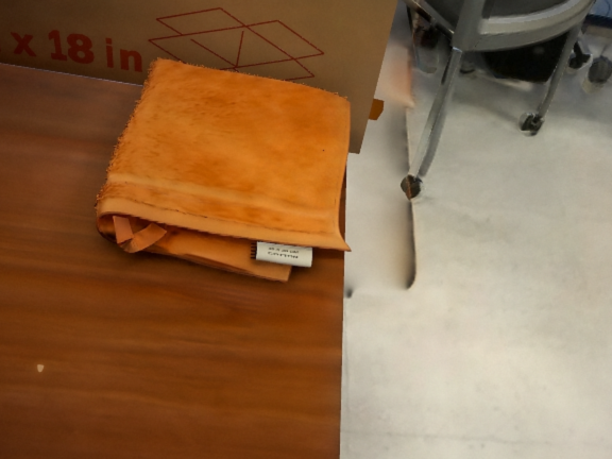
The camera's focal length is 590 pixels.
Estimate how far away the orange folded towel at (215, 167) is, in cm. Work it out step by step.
Actual size ≈ 16.9 cm
Edge pixels: (114, 148), (340, 192)
Apparent size = √((340 − 114)² + (192 − 148)²) = 230 px
Depth = focal length × actual size ÷ apparent size = 590 × 16.9 ÷ 230 = 43.4 cm
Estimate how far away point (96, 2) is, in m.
0.50
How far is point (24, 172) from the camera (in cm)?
44.2
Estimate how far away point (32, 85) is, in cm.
49.5
